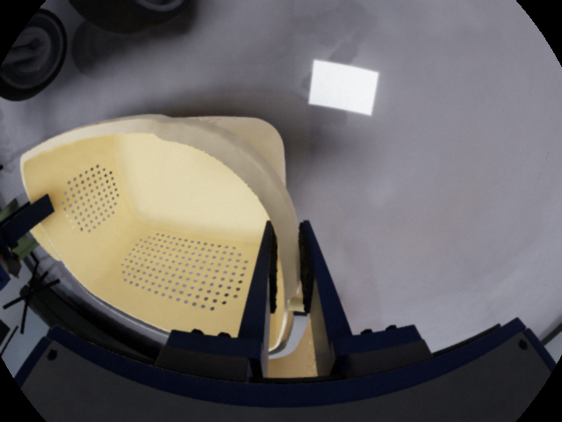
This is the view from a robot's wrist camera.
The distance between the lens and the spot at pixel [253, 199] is 29.8 centimetres.
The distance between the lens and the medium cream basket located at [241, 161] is 7.9 centimetres.
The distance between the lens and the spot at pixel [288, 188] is 30.9 centimetres.
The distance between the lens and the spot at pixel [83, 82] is 23.9 centimetres.
